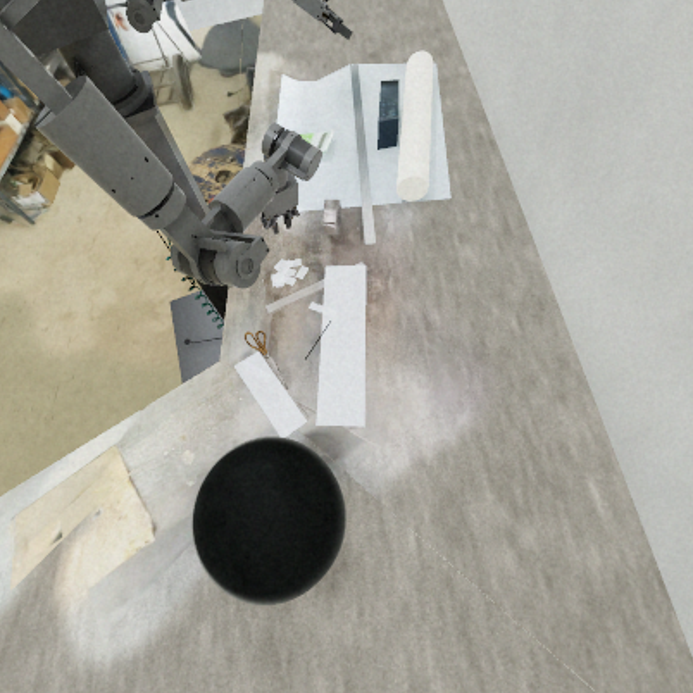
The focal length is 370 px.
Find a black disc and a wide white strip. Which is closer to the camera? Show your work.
Black disc: pixel (259, 535), depth ≈ 70.0 cm
Wide white strip: pixel (338, 405), depth ≈ 91.1 cm
Compare the depths: 70.0 < 91.1
Answer: black disc
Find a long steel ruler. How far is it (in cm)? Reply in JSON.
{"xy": [355, 93], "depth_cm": 137.6}
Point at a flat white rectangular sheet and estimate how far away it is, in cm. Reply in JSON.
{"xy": [285, 416], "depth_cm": 92.2}
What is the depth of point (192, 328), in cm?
169.9
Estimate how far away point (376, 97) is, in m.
1.36
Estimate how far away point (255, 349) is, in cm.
100.8
